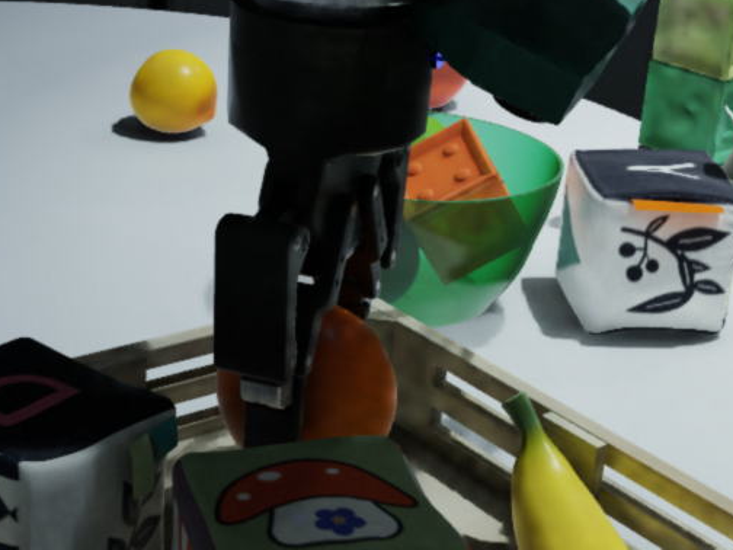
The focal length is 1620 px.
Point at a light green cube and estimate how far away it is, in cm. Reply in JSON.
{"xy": [684, 32], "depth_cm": 95.5}
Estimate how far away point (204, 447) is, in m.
0.70
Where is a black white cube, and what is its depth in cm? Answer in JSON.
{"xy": [662, 224], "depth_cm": 83.1}
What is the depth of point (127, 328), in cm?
81.6
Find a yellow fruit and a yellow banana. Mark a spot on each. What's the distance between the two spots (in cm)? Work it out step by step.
Yellow fruit: at (183, 106), depth: about 108.6 cm
Yellow banana: at (553, 498), depth: about 60.5 cm
Gap across the image: about 25.2 cm
Depth gap = 108.6 - 60.5 = 48.1 cm
Straight-line distance = sqrt(gap across the image^2 + depth gap^2) = sqrt(25.2^2 + 48.1^2) = 54.3 cm
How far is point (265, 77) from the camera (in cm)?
56.5
